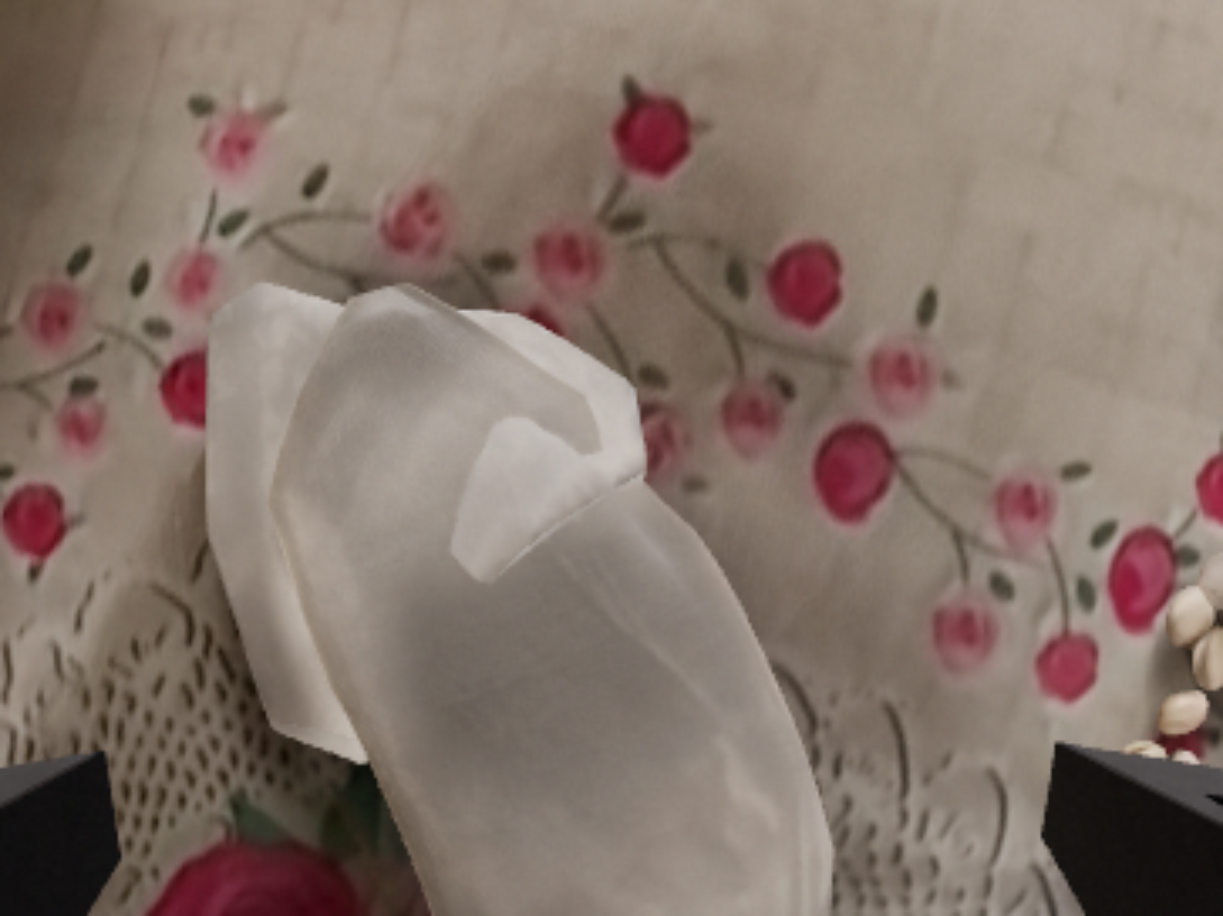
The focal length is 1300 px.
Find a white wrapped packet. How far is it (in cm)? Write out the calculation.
Location: (665, 914)
Edge pixels: (351, 758), (724, 574)
Apparent span = sqrt((724 - 351)^2 + (758 - 574)^2) = 416 px
True span: about 5.2 cm
Distance from the camera = focal length * true span / apparent span = 1300 * 5.2 / 416 = 16.2 cm
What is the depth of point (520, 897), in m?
0.145
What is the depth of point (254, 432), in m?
0.160
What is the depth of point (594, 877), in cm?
14.6
